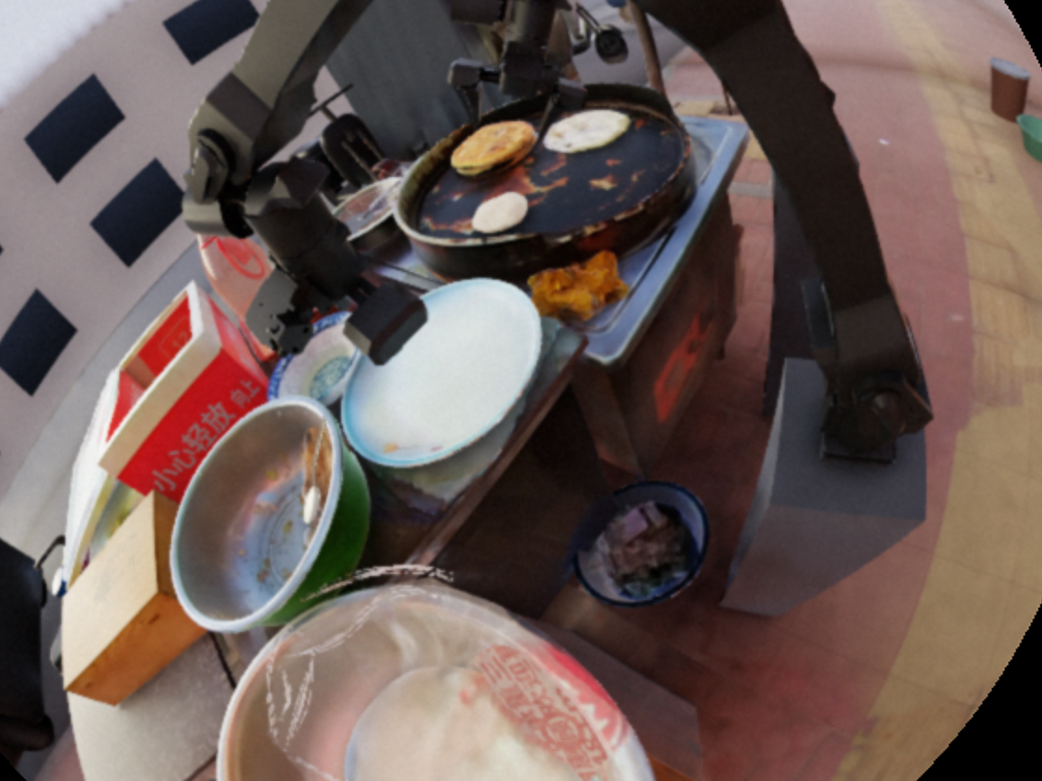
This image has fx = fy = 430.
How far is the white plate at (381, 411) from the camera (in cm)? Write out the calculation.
Physical span ≈ 25.7 cm
Edge pixels: (360, 454), (525, 294)
Span in the image = √((525 − 360)² + (454 − 294)²) = 230 px
Depth = focal length × physical span / span in the image = 430 × 25.7 / 230 = 48.0 cm
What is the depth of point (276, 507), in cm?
48.0
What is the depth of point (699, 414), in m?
1.053
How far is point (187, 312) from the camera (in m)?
0.819
